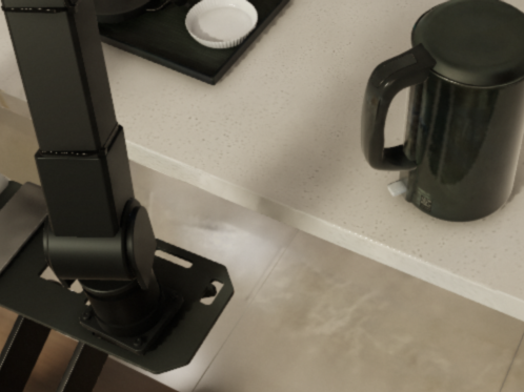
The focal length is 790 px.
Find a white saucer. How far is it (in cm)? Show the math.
Location: (205, 19)
Endpoints: (185, 24), (256, 24)
Span in pixels = 256 − 185 = 71 px
Real span ≈ 10.0 cm
Distance = focal length × real span ÷ span in pixels = 790 × 10.0 ÷ 71 = 111.3 cm
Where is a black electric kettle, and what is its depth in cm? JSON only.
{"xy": [454, 161], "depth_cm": 84.7}
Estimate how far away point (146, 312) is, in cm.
77.8
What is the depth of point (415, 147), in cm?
87.0
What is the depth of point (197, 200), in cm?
202.9
